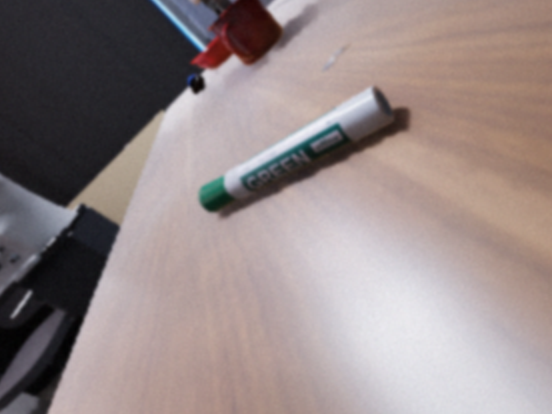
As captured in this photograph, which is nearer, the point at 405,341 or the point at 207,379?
the point at 405,341

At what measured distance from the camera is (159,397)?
0.138 meters

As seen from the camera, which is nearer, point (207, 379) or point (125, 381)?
point (207, 379)

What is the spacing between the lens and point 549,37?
0.309ft

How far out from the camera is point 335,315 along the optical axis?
0.322 ft

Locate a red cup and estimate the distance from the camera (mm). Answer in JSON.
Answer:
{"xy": [253, 29], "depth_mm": 422}

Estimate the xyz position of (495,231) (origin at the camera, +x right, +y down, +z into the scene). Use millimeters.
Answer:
(53, 4, 76)

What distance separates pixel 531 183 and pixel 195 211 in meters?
0.201

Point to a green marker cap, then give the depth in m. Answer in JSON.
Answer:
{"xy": [219, 197], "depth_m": 0.187}

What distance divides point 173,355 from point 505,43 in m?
0.178

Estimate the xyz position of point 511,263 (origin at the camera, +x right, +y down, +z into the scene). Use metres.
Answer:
(0.052, 0.011, 0.071)

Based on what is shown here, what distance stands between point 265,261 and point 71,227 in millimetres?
723

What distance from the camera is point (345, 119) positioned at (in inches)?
5.11

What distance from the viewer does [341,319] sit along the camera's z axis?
0.096 m

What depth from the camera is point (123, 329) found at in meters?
0.201

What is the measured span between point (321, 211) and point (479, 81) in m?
0.075

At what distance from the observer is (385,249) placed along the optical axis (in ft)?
0.320

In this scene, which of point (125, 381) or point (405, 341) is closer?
point (405, 341)

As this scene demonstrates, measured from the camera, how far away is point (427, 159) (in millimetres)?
105
